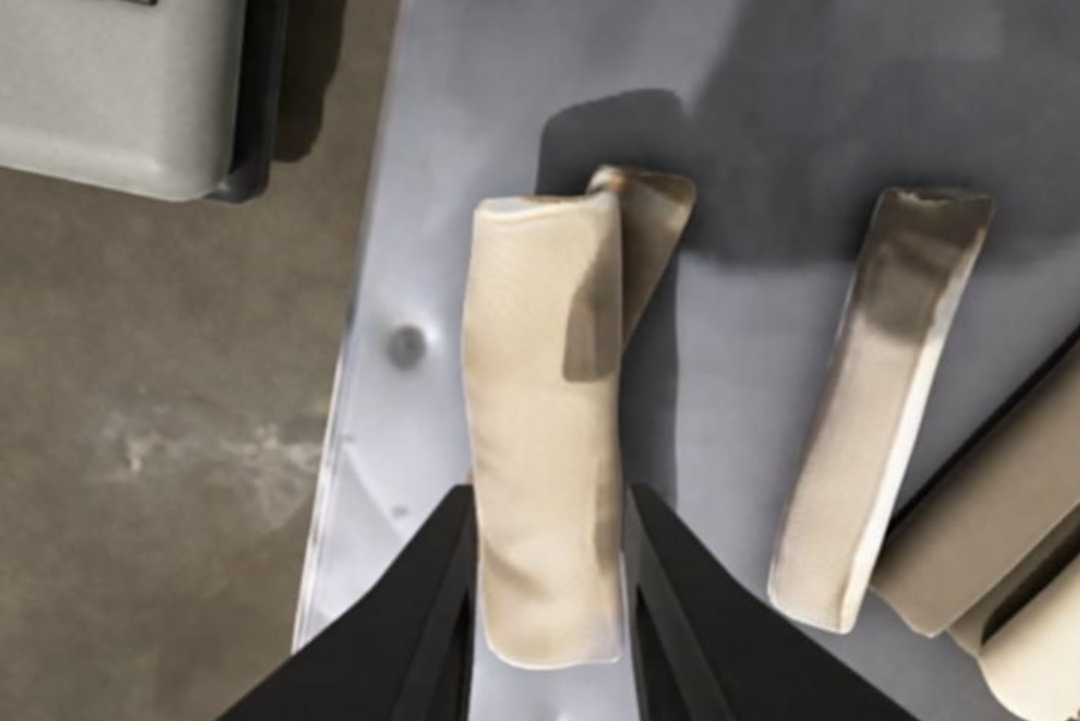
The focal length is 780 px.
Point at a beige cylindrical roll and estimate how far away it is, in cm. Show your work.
Pixel: (550, 549)
Edge pixels: (470, 430), (616, 429)
Size in the image = √((616 − 470)² + (430 − 429)²) = 146 px
Physical size ≈ 2.8 cm
Distance = focal length × physical size ÷ size in the image = 780 × 2.8 ÷ 146 = 15.0 cm
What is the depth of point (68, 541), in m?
0.893
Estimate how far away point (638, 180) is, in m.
0.148
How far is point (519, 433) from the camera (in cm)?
14.7
